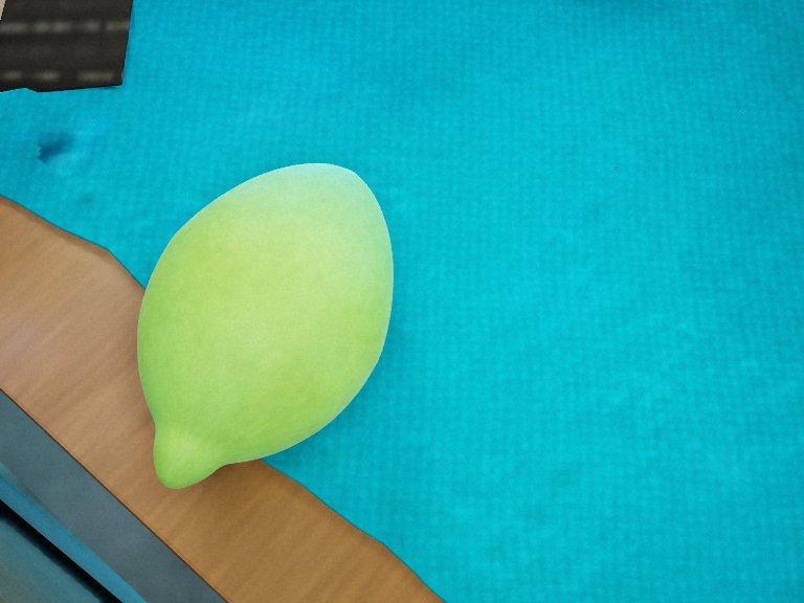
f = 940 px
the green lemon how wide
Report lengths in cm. Approx. 5 cm.
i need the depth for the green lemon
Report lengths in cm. Approx. 16 cm.
